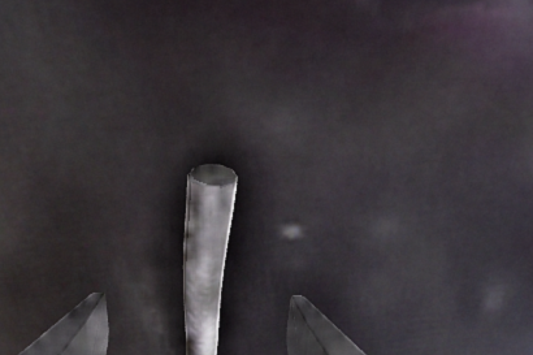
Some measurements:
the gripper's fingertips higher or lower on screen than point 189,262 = lower
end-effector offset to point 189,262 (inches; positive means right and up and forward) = -0.1, 0.4, 0.3
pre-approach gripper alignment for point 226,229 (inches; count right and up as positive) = 0.3, 0.8
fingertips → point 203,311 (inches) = 0.3
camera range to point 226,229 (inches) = 4.3
